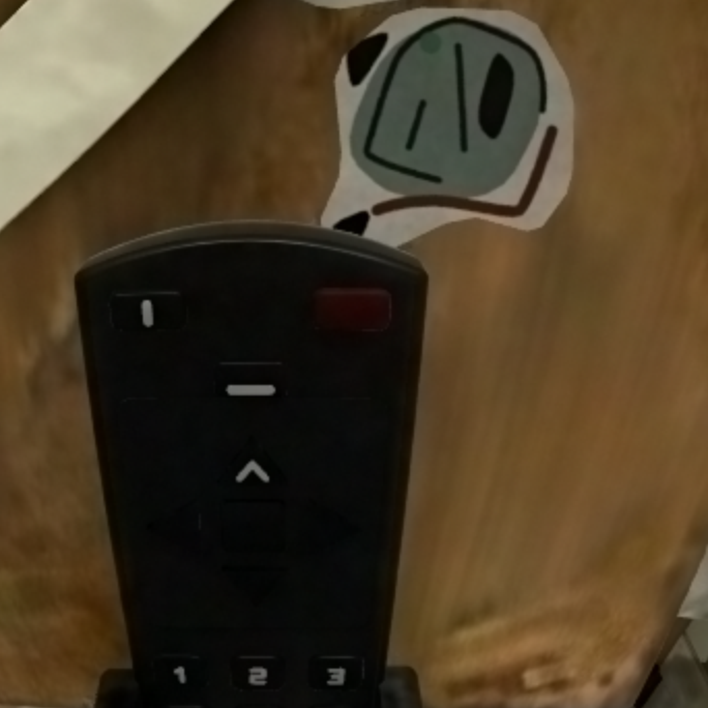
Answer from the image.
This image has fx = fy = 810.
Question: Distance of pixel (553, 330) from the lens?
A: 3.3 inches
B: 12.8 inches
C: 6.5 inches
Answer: C

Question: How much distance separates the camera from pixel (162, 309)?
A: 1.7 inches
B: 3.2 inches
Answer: B

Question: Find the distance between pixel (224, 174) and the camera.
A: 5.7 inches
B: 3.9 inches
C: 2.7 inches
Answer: A

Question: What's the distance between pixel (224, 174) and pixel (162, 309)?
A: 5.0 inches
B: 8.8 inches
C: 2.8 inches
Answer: C

